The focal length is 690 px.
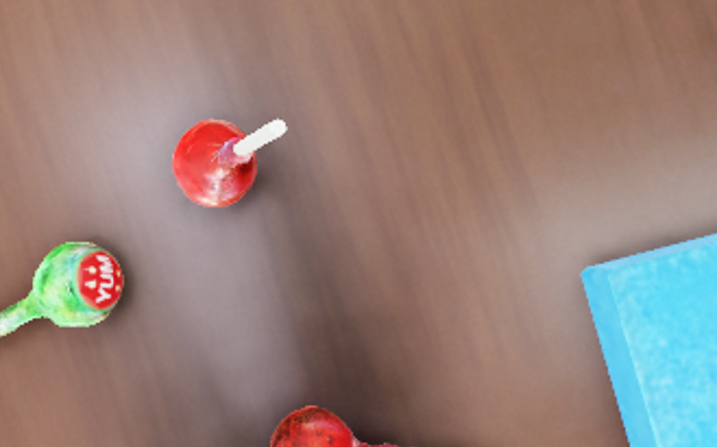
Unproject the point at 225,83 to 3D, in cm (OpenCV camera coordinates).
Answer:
(-4.5, -4.6, 22.4)

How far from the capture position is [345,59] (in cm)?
23.0

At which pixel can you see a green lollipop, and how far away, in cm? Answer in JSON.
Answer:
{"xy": [96, 278], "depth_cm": 19.4}

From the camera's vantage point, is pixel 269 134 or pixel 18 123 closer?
pixel 269 134

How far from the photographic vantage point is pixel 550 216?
9.37 inches

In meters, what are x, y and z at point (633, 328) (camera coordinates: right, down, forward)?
(0.083, 0.032, 0.221)

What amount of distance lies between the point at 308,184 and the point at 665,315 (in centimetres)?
11.8

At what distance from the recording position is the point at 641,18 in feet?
0.805

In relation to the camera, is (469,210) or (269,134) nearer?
(269,134)

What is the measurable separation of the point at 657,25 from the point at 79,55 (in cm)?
19.4

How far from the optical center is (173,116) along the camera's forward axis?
222 mm

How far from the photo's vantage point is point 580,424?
9.31 inches

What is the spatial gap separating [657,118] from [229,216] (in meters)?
0.147

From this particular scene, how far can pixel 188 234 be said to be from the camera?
22.1 cm

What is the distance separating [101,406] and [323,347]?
75mm

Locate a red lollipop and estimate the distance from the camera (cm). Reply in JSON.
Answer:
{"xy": [208, 153], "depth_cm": 19.6}

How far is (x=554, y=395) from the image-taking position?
0.773 ft

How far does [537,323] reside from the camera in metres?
0.236
